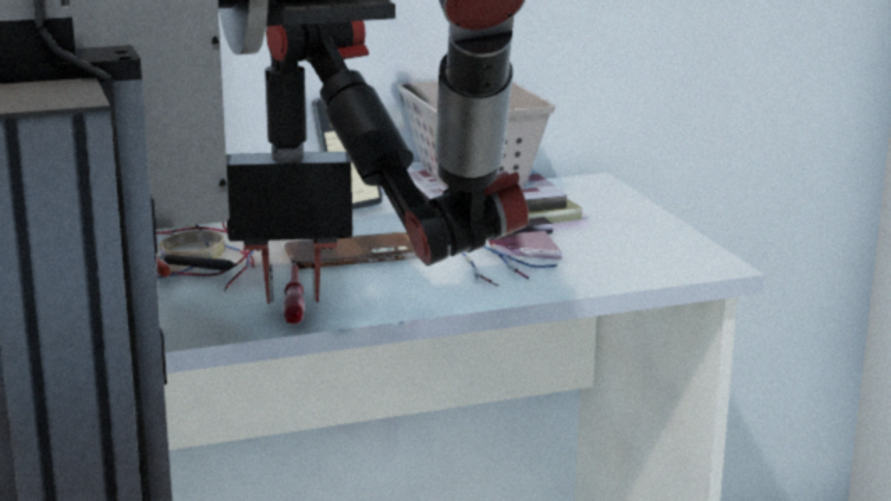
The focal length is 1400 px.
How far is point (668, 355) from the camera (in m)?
1.941
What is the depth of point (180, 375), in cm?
196.5
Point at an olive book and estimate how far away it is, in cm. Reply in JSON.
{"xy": [561, 216], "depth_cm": 191.6}
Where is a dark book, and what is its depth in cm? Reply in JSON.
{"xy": [546, 203], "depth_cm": 190.9}
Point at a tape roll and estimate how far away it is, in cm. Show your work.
Position in the image: (176, 240)
Edges: (158, 244), (225, 244)
Apparent span = 225 − 158 = 67 px
True span ≈ 8.7 cm
Depth = focal length × true span / apparent span = 1400 × 8.7 / 67 = 181.8 cm
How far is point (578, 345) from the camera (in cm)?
216.8
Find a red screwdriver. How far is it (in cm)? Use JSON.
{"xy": [297, 288], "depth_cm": 164.6}
